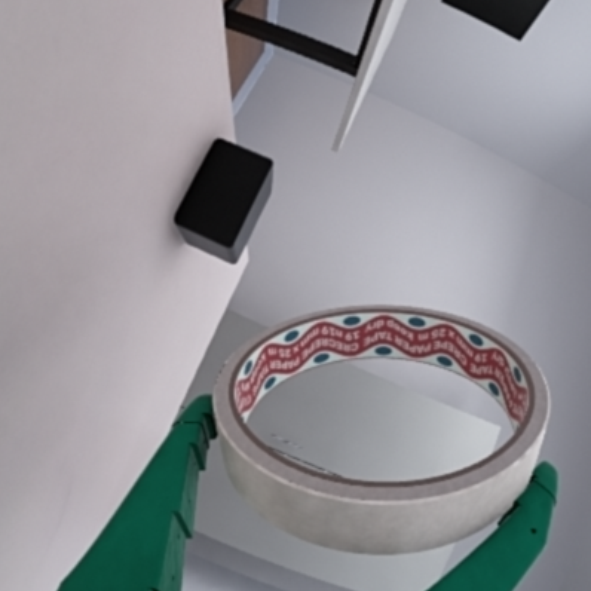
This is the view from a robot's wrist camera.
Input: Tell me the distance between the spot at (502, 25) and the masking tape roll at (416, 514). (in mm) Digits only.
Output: 1949
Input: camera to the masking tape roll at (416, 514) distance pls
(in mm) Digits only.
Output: 89
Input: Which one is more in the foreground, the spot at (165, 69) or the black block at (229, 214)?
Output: spot at (165, 69)
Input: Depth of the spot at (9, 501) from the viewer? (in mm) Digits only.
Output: 147
